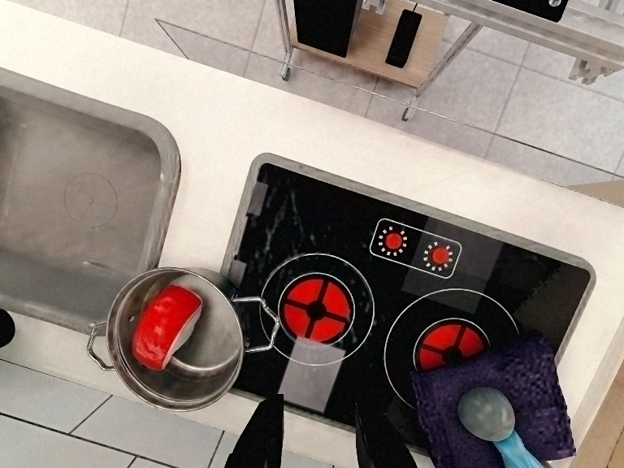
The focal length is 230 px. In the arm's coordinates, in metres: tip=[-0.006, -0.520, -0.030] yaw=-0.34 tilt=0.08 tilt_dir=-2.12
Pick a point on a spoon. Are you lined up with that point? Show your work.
Spoon: pixel (485, 415)
Spot straight below the gripper: (317, 346)
Error right in the image ≈ 0.117 m
Error up in the image ≈ -0.033 m
Image right, in the arm's axes = (cos(yaw), sin(yaw)) = (cos(-0.34), sin(-0.34)) = (0.943, -0.333)
Image up, in the arm's axes = (-sin(yaw), cos(yaw)) = (0.333, 0.943)
Move = error right · image right + error up · image up = 0.117 · (0.943, -0.333) + (-0.033) · (0.333, 0.943) = (0.099, -0.070) m
New position = tip + move = (-0.006, -0.520) + (0.099, -0.070) = (0.093, -0.590) m
Distance to move = √(0.099² + (-0.070)²) = 0.121 m
Lined up (within 0.02 m)? 0.121 ≥ 0.02, so no
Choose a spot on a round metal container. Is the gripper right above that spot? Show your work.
Round metal container: pixel (223, 318)
Spot straight below the gripper: (317, 346)
Error right in the image ≈ -0.074 m
Error up in the image ≈ 0.025 m
Image right, in the arm's axes = (cos(yaw), sin(yaw)) = (cos(-0.34), sin(-0.34)) = (0.943, -0.333)
Image up, in the arm's axes = (-sin(yaw), cos(yaw)) = (0.333, 0.943)
Move = error right · image right + error up · image up = -0.074 · (0.943, -0.333) + 0.025 · (0.333, 0.943) = (-0.061, 0.048) m
New position = tip + move = (-0.006, -0.520) + (-0.061, 0.048) = (-0.067, -0.472) m
Distance to move = √((-0.061)² + 0.048²) = 0.078 m
Lined up (within 0.02 m)? 0.078 ≥ 0.02, so no
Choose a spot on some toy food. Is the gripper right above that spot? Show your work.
Toy food: pixel (158, 332)
Spot straight below the gripper: (317, 346)
Error right in the image ≈ -0.106 m
Error up in the image ≈ 0.028 m
Image right, in the arm's axes = (cos(yaw), sin(yaw)) = (cos(-0.34), sin(-0.34)) = (0.943, -0.333)
Image up, in the arm's axes = (-sin(yaw), cos(yaw)) = (0.333, 0.943)
Move = error right · image right + error up · image up = -0.106 · (0.943, -0.333) + 0.028 · (0.333, 0.943) = (-0.091, 0.062) m
New position = tip + move = (-0.006, -0.520) + (-0.091, 0.062) = (-0.097, -0.458) m
Distance to move = √((-0.091)² + 0.062²) = 0.110 m
Lined up (within 0.02 m)? 0.110 ≥ 0.02, so no
